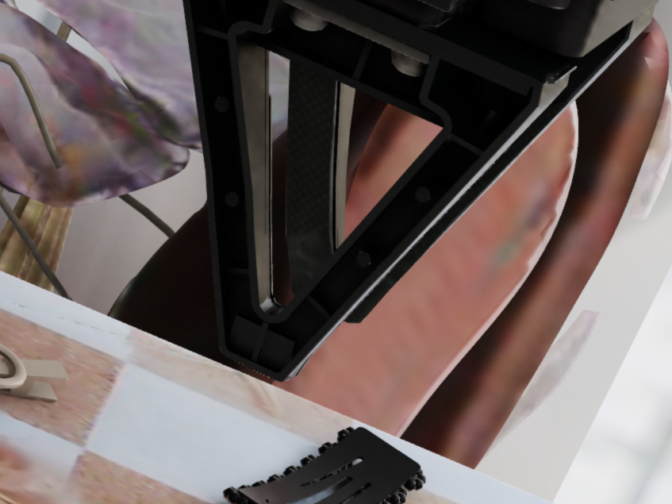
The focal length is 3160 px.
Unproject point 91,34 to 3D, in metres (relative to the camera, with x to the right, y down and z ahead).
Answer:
(-0.096, -0.085, 1.241)

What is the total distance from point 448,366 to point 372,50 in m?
0.642

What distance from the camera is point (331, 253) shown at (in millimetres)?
596

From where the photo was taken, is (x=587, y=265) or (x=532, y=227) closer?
(x=532, y=227)

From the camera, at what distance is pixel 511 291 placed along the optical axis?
116.4cm

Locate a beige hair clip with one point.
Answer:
(22, 377)

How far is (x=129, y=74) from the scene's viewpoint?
122.1 centimetres

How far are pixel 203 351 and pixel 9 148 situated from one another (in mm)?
107

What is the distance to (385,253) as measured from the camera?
0.550 meters

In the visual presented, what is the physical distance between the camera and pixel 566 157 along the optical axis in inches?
45.17

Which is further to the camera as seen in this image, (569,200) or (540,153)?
(569,200)

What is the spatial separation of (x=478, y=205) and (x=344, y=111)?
1.791 ft

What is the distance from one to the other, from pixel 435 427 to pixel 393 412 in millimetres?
112

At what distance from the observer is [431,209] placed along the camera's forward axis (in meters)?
0.533

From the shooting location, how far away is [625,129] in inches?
49.05

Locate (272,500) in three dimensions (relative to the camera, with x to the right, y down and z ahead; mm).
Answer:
(-16, 63, 797)

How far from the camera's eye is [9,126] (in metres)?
1.184

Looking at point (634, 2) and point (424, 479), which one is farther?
point (424, 479)
